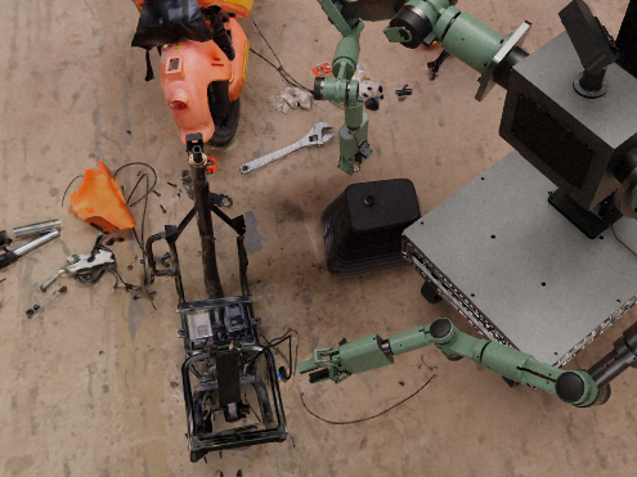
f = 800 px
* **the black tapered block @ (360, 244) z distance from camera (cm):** 241
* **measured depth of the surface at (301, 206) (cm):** 268
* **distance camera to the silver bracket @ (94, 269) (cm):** 258
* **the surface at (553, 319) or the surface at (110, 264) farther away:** surface at (110, 264)
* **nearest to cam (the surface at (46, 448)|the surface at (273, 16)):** surface at (46, 448)
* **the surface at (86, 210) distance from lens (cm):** 268
